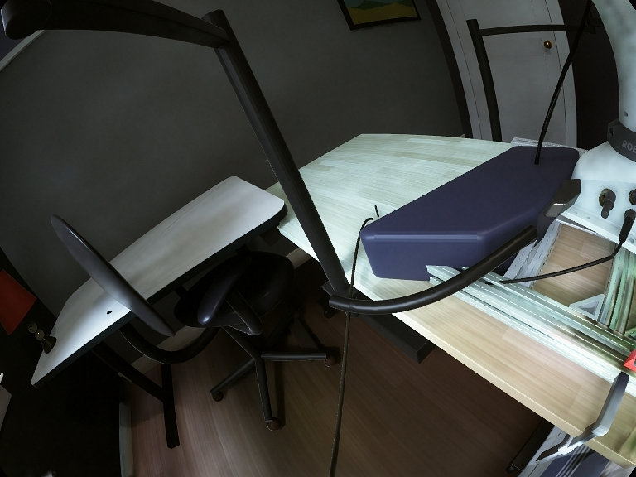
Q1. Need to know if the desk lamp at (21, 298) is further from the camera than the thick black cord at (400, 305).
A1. yes

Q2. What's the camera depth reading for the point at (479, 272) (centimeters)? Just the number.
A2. 25.9

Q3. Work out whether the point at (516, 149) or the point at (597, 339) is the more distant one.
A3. point at (516, 149)

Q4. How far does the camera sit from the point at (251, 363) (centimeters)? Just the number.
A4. 107.8

